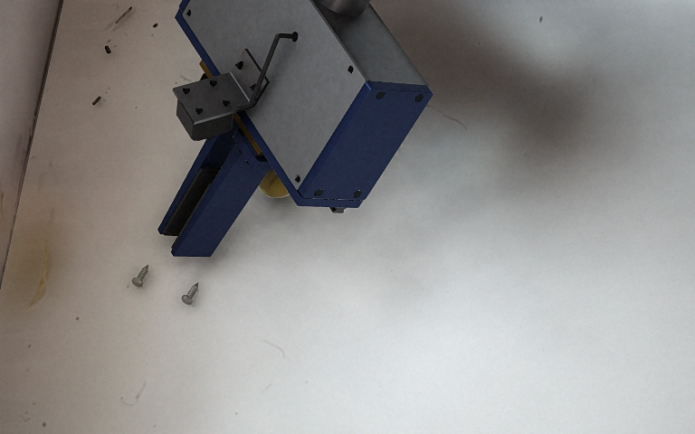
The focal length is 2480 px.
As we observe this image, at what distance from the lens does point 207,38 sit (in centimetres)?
135.5

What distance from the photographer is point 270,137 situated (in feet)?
4.306

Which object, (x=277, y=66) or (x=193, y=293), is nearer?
(x=277, y=66)

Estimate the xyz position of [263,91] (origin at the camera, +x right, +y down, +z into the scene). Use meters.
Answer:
(-0.044, -0.067, 1.317)

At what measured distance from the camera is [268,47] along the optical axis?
1315mm

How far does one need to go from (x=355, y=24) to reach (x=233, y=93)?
8.0 cm

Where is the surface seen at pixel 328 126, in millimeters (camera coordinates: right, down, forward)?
(-10, -47, 1277)

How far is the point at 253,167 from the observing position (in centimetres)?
132.8

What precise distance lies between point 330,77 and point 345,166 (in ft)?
0.158

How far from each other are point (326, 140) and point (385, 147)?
3.5cm

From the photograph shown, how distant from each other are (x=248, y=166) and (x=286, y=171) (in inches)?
2.34

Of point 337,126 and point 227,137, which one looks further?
point 227,137

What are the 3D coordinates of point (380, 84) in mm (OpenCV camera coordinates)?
(17, -67, 1260)

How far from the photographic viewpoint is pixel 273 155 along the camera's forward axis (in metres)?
1.310

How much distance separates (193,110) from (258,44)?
50 mm

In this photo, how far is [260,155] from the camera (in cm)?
132.8

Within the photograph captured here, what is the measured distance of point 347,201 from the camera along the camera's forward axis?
1.313 meters

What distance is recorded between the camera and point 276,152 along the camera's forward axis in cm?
130.8

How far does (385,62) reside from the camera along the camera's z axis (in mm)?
1279
